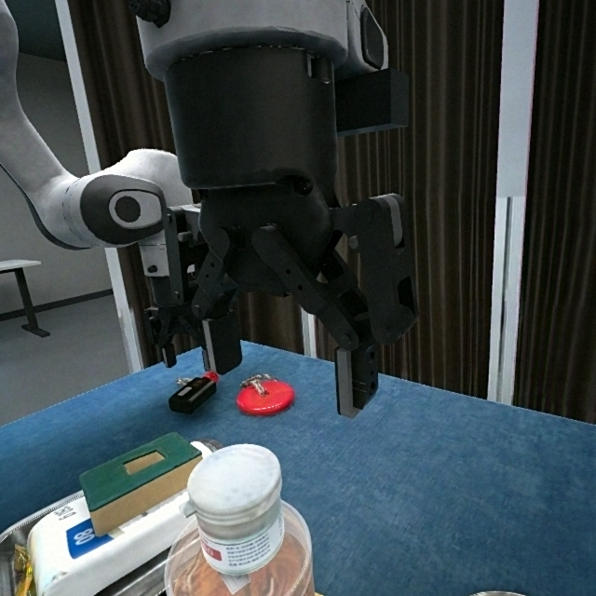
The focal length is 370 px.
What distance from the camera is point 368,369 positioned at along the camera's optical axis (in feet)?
0.566

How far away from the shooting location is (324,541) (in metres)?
0.361

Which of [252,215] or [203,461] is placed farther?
[203,461]

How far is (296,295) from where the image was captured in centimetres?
16.7

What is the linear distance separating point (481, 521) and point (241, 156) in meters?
0.411

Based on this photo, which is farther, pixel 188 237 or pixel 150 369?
pixel 150 369

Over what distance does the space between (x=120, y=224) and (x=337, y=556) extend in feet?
1.426

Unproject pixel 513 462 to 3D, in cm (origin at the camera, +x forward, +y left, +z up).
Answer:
(44.3, -25.7, -19.6)

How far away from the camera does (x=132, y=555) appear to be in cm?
33.6

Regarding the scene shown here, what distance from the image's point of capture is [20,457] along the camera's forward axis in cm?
53.4

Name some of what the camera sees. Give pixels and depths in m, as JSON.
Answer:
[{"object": "red disc", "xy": [250, 394], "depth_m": 0.627}, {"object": "small white jar", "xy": [240, 552], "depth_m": 0.193}]

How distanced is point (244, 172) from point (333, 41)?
61 mm

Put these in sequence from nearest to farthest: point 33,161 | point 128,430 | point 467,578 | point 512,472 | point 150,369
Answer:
point 467,578 < point 512,472 < point 33,161 < point 128,430 < point 150,369

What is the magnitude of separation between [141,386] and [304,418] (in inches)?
13.93

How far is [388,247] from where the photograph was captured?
0.464 feet

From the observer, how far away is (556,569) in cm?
31.7

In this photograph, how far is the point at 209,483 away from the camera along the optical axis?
0.663 feet

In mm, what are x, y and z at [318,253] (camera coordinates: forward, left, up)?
(166, -9, 20)
